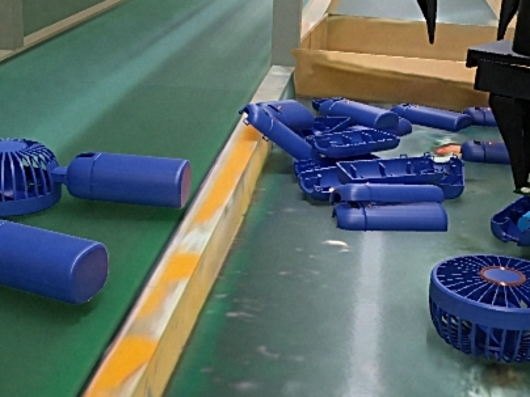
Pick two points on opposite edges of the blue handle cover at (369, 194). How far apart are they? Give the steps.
Real span ≈ 9.5 cm
Opposite edges: (330, 194), (443, 194)
Apparent span = 443 - 330 = 113 px
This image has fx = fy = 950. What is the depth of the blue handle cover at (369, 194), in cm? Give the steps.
Depth = focal length × real span / apparent span = 950 × 9.5 / 113 = 79.9 cm
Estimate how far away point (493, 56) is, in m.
0.66
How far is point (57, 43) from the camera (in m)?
1.39
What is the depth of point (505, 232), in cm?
76.6
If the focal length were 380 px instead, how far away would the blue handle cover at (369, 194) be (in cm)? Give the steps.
Depth = focal length × real span / apparent span = 380 × 9.5 / 113 = 31.9 cm
